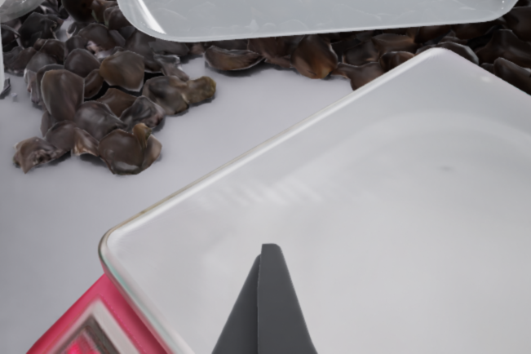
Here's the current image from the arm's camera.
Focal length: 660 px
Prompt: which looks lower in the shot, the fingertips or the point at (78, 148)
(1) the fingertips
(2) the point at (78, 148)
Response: 1

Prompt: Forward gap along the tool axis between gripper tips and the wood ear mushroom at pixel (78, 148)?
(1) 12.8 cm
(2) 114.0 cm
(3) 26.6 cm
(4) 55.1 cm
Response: 3

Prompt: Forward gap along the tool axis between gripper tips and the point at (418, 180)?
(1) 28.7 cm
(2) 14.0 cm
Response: 2

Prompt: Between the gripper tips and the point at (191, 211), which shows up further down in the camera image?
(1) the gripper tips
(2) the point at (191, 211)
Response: 1

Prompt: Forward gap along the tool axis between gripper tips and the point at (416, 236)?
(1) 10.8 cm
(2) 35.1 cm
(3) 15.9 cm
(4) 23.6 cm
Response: 1

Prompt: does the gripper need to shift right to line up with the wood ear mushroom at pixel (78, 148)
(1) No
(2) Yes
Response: 1

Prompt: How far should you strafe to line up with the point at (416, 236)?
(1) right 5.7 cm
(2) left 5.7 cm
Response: 1

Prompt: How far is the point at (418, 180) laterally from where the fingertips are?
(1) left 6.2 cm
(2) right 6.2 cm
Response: 2

